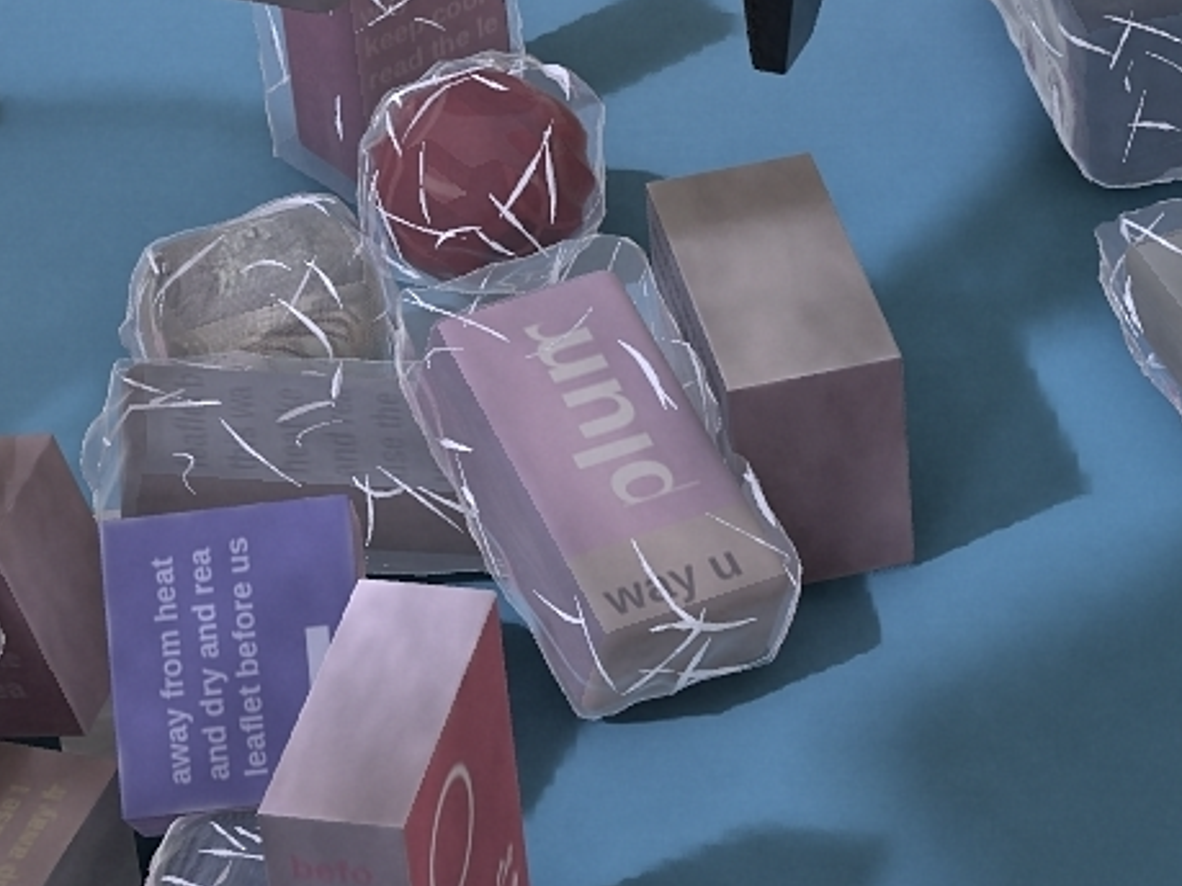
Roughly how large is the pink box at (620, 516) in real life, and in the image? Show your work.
Physical size ≈ 7.2 cm
Endpoints: (493, 262), (702, 679)
Size in pixels = √((702 − 493)² + (679 − 262)²) = 466 px
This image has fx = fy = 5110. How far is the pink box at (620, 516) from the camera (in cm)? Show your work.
Depth = focal length × physical size ÷ size in pixels = 5110 × 7.2 ÷ 466 = 79.0 cm
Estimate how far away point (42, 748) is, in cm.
72.4
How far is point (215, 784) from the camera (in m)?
0.71
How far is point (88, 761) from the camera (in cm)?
72.1
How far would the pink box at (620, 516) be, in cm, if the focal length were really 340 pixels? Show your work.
Depth = focal length × physical size ÷ size in pixels = 340 × 7.2 ÷ 466 = 5.3 cm
